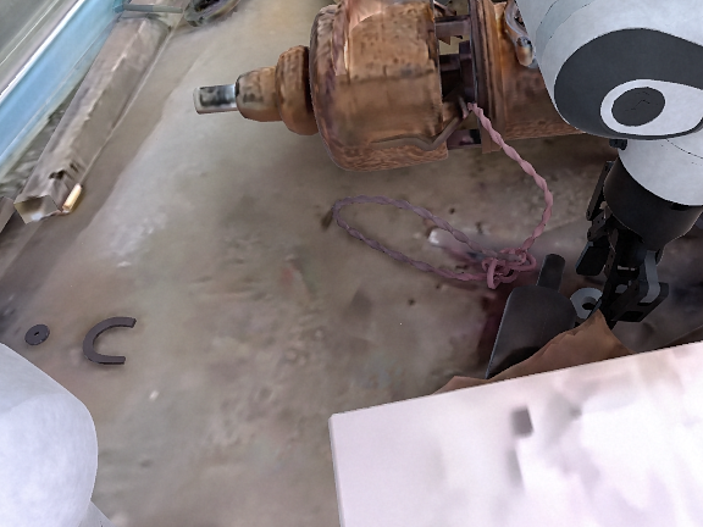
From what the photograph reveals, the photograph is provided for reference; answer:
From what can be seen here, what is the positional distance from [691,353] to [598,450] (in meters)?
0.08

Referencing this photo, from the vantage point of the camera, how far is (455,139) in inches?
35.76

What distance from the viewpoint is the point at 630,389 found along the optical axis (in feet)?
1.75

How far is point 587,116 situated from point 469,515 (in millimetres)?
244

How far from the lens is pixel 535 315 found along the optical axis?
779mm

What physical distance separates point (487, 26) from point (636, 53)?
32.8 centimetres

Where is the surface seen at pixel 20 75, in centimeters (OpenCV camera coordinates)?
(-37.0, -21.3, 113.2)

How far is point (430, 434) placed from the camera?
1.760ft

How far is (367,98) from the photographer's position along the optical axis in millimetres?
860

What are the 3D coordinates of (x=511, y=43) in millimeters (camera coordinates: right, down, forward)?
(144, -198, 858)

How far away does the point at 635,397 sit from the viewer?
53.1 centimetres

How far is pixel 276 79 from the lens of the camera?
3.016 feet

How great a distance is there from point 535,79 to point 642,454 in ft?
1.44

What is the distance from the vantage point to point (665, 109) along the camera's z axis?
1.864ft

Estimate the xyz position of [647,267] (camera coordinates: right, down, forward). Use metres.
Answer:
(0.222, 0.004, 0.714)

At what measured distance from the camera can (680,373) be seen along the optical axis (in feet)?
1.75
